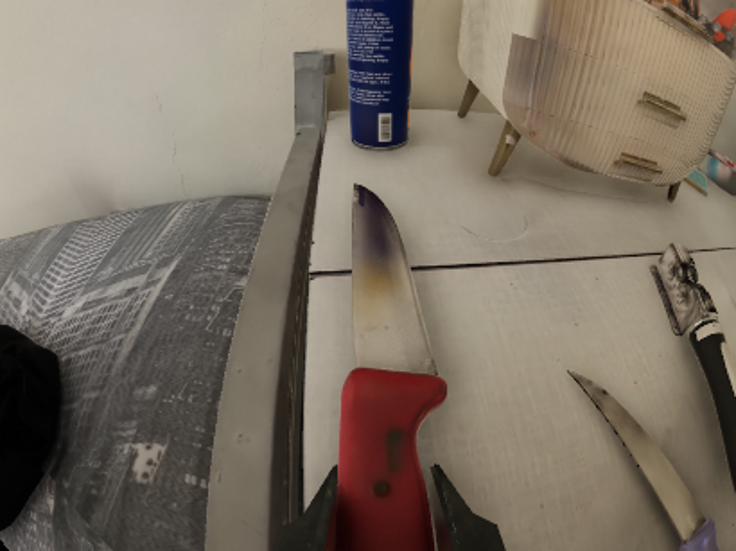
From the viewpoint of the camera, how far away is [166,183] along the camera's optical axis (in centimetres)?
43.9

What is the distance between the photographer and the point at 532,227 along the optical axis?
21.1 centimetres

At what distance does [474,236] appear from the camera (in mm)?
204

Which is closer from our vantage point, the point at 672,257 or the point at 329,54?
the point at 672,257

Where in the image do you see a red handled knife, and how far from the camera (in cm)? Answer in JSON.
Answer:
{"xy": [379, 539], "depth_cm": 6.8}

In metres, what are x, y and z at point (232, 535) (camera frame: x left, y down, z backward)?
(0.060, 0.114, -0.100)

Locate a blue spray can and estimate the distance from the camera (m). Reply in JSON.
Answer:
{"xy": [385, 67], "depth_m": 0.222}

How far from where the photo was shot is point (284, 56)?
0.325 m

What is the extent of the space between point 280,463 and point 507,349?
0.128m

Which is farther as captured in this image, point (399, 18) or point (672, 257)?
point (399, 18)

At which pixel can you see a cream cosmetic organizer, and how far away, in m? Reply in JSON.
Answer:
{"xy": [623, 29], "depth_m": 0.117}

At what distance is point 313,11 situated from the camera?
28.5 centimetres

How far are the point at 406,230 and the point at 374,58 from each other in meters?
0.146

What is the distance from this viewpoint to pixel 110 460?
183mm

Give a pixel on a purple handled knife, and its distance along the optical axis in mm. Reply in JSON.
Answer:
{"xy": [641, 446], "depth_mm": 100}

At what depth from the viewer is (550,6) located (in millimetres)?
128

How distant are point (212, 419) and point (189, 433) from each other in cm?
2.5

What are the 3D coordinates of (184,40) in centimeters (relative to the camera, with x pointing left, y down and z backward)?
(23.8, -29.5, -28.5)

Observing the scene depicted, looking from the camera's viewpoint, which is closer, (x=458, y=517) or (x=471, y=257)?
(x=458, y=517)

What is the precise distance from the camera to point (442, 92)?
0.371m

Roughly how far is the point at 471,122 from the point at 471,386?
316 millimetres
